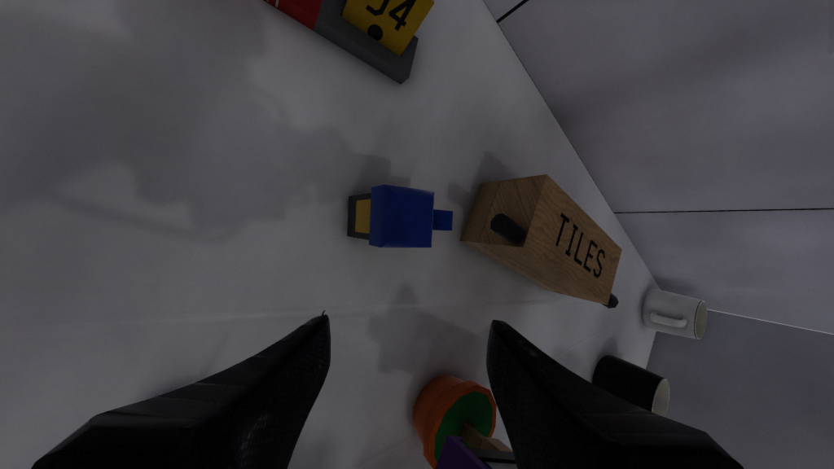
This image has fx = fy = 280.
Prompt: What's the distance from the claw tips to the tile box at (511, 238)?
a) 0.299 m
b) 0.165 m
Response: b

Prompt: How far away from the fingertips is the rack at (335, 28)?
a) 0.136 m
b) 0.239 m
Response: b

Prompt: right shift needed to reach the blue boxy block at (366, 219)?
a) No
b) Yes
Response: a

